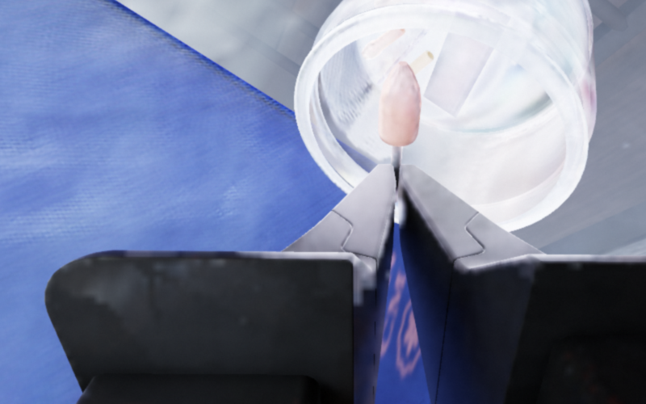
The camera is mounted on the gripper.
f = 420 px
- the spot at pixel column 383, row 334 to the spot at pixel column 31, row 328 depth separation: 31 mm
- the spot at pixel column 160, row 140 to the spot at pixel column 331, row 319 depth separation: 115 mm
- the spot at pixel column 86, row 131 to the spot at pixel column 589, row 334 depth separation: 110 mm
